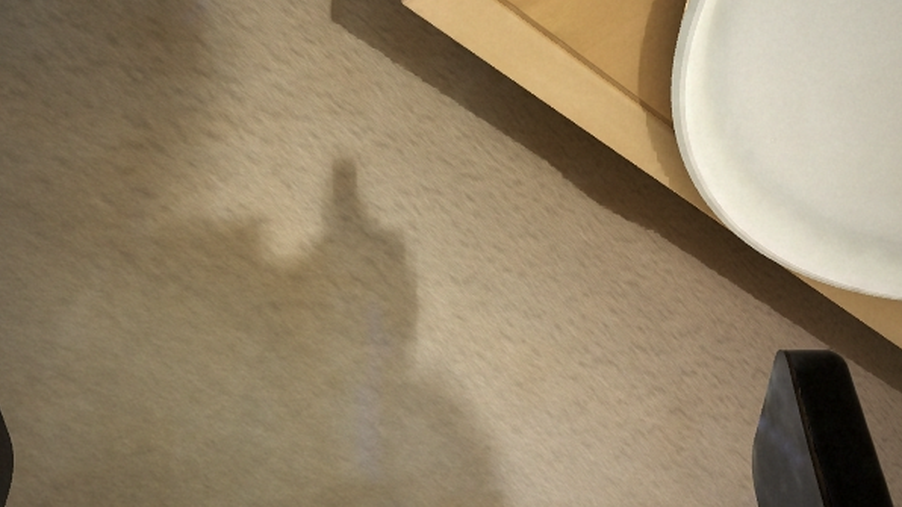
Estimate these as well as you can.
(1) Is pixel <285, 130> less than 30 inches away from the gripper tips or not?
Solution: yes
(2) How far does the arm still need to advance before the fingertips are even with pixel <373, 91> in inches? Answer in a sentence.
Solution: Projected onto the approach axis, the distance from the fingertips to pixel <373, 91> comes to 12.0 inches.
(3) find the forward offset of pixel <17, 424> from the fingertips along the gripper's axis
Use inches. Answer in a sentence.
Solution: Pixel <17, 424> lies ahead of the gripper tips, along the gripper axis, by 3.8 inches.
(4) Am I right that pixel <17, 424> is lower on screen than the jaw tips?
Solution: Yes.
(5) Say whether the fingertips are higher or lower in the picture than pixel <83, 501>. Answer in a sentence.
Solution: The fingertips are higher in the picture.
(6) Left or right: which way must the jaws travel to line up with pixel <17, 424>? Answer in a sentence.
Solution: In this image, pixel <17, 424> sits on the gripper's left.
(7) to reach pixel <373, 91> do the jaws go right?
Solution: no
